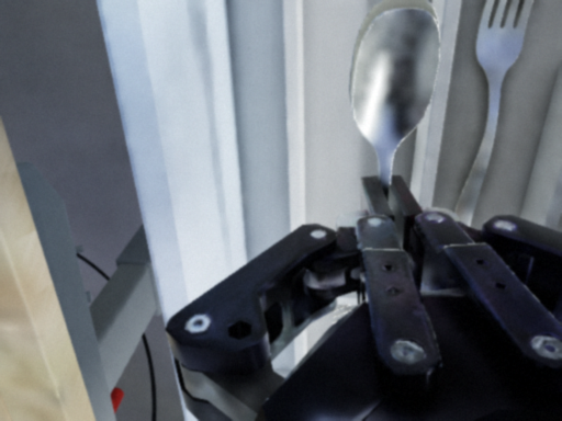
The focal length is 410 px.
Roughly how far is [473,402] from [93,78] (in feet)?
3.73

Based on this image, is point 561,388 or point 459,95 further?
point 459,95

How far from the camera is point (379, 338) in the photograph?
80 millimetres

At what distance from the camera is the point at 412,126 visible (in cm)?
15.3

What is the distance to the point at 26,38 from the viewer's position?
997 millimetres

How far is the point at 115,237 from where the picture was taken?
1242 mm

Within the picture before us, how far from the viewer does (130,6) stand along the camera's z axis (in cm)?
13.4

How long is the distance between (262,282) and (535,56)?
224 mm

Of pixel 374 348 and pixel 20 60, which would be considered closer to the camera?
pixel 374 348

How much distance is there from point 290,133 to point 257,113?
0.04 meters

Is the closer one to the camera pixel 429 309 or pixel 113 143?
pixel 429 309

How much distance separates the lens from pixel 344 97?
25.5 cm

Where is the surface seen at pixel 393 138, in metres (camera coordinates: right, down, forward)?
(0.043, -0.027, 0.155)

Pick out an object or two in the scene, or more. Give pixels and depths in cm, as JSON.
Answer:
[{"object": "metal fork", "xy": [497, 42], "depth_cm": 23.0}]

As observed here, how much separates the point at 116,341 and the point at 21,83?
87.9cm

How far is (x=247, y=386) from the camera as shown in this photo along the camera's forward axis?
0.09 metres

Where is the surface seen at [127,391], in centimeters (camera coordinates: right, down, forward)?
(-58.6, 69.5, 157.0)

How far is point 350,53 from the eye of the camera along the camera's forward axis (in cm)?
24.2
